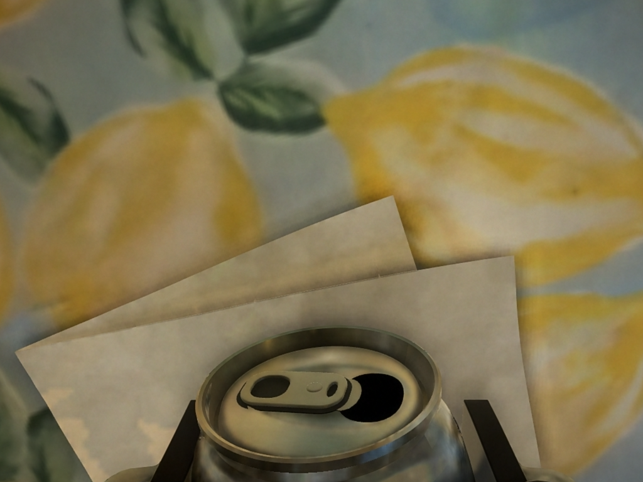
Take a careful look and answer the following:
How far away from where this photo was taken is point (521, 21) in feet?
0.547

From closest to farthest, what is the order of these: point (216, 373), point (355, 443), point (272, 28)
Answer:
point (355, 443), point (216, 373), point (272, 28)

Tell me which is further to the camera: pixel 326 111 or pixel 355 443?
pixel 326 111

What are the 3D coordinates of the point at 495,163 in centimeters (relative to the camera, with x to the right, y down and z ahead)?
(5.1, -2.3, 17.7)

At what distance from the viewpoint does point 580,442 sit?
0.199 metres

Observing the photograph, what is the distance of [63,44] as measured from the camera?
0.172 metres

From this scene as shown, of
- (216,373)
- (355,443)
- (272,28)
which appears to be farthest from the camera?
(272,28)

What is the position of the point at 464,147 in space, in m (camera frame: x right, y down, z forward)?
(0.042, -0.027, 0.176)

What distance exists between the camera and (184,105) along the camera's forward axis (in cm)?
17.5

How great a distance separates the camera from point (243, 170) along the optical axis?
0.588 feet

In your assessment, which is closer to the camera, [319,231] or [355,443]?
[355,443]

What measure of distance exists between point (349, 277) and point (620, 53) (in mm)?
100

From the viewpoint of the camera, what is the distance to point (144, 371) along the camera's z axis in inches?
7.54

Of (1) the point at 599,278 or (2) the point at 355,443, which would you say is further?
(1) the point at 599,278

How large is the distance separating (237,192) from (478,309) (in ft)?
0.260

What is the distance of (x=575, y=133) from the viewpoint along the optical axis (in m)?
0.174

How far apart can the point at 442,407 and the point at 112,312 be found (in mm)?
108

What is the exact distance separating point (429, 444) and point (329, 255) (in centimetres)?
7.3

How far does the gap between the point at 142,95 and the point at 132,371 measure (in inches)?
3.34

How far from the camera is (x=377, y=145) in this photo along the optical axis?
17.6 cm

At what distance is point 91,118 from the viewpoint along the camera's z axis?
0.580 feet

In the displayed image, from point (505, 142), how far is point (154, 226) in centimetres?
10.7

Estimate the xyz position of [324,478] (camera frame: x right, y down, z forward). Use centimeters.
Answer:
(0.1, 4.4, 11.1)
